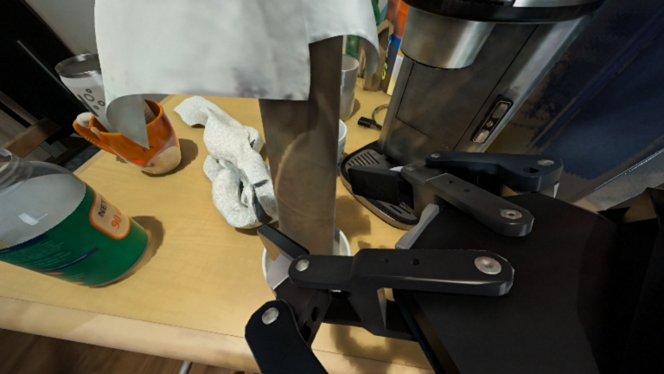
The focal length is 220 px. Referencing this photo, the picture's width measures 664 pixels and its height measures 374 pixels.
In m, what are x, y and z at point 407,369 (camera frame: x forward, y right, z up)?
(0.220, 0.077, -0.185)

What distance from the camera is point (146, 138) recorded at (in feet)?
0.356

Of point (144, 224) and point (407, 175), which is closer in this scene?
point (407, 175)

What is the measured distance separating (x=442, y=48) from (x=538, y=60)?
0.100 m

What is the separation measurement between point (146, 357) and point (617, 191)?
52.83 inches

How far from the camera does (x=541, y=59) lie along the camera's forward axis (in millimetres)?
194

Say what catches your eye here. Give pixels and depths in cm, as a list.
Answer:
- white towel (237, 200): 29.3 cm
- clear plastic jar (81, 231): 19.6 cm

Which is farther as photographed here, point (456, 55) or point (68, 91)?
point (68, 91)

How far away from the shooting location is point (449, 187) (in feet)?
0.303

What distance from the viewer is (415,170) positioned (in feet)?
0.393

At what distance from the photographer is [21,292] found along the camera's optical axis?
24.0cm

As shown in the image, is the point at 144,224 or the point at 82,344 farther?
the point at 82,344

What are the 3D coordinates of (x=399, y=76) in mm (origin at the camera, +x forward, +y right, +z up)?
(304, 96, 155)

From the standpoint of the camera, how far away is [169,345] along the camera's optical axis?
0.220m

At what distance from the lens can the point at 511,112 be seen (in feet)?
0.769

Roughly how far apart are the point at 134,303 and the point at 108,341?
0.117ft

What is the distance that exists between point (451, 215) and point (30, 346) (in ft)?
4.824

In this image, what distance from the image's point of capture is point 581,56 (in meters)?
0.287
